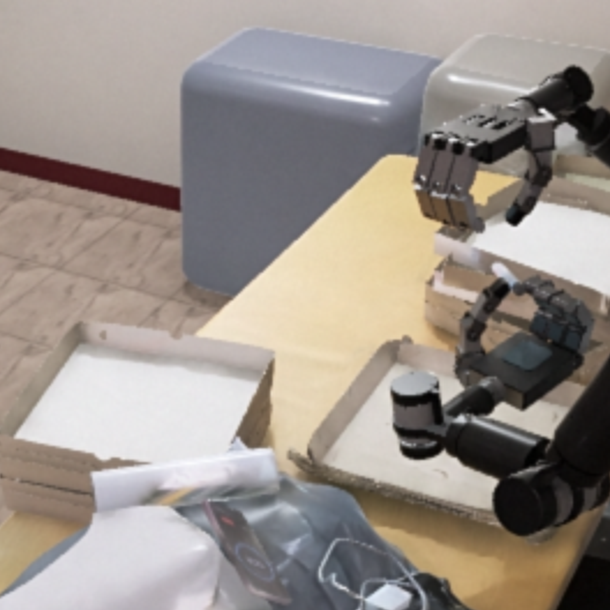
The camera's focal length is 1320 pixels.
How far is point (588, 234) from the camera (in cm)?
237.6
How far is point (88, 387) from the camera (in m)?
2.101
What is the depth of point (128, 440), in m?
1.982
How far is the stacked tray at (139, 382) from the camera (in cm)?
210.8
